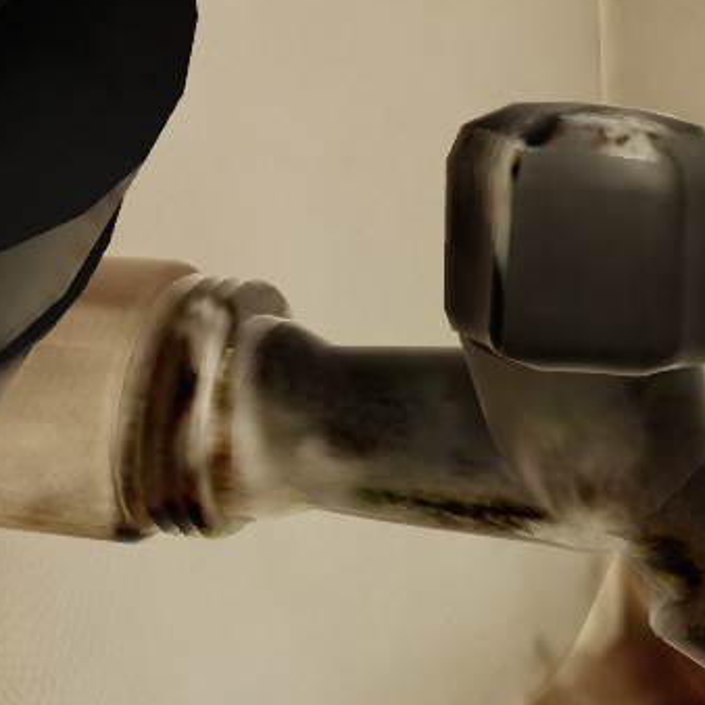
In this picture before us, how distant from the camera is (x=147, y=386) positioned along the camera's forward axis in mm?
470

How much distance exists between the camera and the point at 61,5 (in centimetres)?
24.5

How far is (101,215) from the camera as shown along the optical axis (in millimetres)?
240

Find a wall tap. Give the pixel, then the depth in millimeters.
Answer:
(197,401), 468 millimeters

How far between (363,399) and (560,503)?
23 mm

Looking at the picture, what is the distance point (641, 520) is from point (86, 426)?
57mm

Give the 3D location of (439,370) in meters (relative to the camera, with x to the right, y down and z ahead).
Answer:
(0.008, 0.002, 0.462)

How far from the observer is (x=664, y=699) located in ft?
2.868

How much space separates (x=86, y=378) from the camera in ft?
1.545

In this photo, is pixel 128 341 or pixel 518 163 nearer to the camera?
pixel 518 163

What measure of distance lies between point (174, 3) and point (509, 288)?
17.7 centimetres

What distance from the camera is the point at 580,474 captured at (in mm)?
449

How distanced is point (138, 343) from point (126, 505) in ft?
0.054

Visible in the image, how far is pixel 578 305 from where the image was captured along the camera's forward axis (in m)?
0.424

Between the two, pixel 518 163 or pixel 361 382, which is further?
pixel 361 382

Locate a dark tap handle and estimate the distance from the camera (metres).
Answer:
[622,270], 0.422 metres

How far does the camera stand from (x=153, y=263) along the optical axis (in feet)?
1.573

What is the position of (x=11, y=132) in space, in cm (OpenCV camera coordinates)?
(-1.7, -1.1, 23.7)
